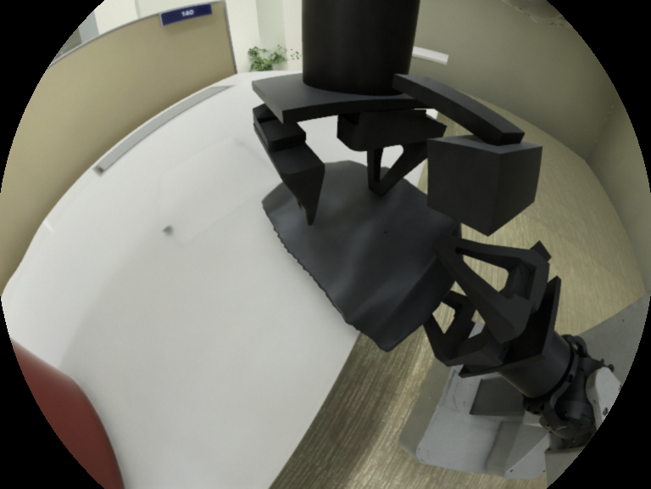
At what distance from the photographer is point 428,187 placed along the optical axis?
0.065 metres

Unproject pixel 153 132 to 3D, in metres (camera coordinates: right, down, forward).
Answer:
(-0.434, -0.282, 0.410)

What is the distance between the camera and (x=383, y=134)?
10.3 centimetres

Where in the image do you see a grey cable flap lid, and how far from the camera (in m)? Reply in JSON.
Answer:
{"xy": [166, 117], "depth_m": 0.465}

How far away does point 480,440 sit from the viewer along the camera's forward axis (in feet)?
1.289

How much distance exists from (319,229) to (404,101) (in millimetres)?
116

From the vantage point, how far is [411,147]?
0.429 ft

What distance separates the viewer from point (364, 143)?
3.99 inches

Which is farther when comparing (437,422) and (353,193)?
(437,422)

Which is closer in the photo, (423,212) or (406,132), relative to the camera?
(406,132)

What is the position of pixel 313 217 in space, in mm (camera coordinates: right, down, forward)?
(-9, -18, 156)

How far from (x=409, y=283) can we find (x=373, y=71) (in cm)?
13.3

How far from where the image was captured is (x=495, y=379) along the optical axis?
442 mm

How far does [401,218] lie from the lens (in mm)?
171

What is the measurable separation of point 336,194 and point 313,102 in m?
0.123

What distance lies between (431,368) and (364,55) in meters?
0.917

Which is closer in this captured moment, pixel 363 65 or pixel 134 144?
pixel 363 65

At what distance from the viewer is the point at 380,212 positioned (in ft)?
0.574
